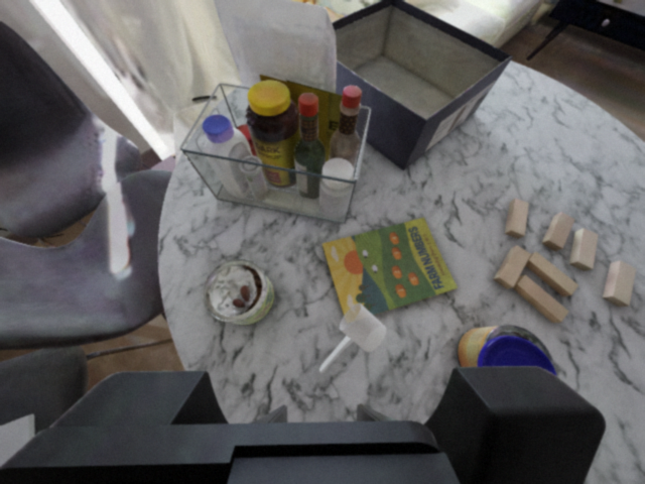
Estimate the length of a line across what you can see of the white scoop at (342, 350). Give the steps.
Actual size ≈ 10.4 cm
Edges: (322, 373), (373, 316)
Size in pixels = √((373 − 322)² + (373 − 316)²) = 76 px
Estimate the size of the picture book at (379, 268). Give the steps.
Actual size ≈ 19.0 cm
Edges: (333, 284), (439, 250)
Size in pixels = √((439 − 333)² + (284 − 250)²) = 111 px
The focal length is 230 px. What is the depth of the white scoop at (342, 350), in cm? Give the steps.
Distance = focal length × actual size / size in pixels = 230 × 10.4 / 76 = 31.5 cm
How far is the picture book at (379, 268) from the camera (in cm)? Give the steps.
Distance = focal length × actual size / size in pixels = 230 × 19.0 / 111 = 39.4 cm
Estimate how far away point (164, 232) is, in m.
0.41
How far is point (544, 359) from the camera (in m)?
0.28
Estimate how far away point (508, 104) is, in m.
0.56
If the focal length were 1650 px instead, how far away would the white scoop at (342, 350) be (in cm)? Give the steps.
Distance = focal length × actual size / size in pixels = 1650 × 10.4 / 76 = 225.8 cm
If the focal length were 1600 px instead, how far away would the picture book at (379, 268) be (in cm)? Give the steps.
Distance = focal length × actual size / size in pixels = 1600 × 19.0 / 111 = 273.9 cm
